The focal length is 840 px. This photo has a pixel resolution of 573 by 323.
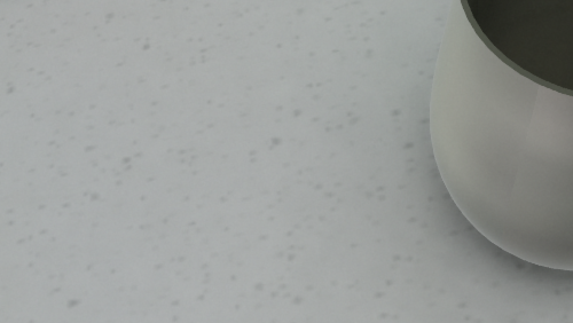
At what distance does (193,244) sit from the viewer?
0.996 feet

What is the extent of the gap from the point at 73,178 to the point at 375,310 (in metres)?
0.127

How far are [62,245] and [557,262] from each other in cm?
17.5

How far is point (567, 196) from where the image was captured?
0.212 m

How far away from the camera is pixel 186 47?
13.60 inches

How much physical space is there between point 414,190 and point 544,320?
0.202 feet

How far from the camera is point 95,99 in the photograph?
1.118ft

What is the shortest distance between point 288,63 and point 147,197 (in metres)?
0.076

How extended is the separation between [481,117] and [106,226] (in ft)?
0.519

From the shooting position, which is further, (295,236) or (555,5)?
(295,236)

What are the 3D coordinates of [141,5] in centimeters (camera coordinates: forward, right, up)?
(36.0, -6.2, 6.7)

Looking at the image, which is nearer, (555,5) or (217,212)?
(555,5)

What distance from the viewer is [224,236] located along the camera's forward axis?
11.93 inches

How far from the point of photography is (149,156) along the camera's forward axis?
324 millimetres

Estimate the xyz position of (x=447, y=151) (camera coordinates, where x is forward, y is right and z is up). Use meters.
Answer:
(0.240, 0.046, 0.003)

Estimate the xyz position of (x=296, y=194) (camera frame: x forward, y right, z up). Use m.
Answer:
(0.306, 0.003, -0.012)

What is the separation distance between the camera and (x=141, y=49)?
1.144ft

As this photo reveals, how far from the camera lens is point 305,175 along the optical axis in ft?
1.014

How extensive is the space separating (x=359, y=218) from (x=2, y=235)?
0.135 m

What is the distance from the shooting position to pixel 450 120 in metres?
0.229
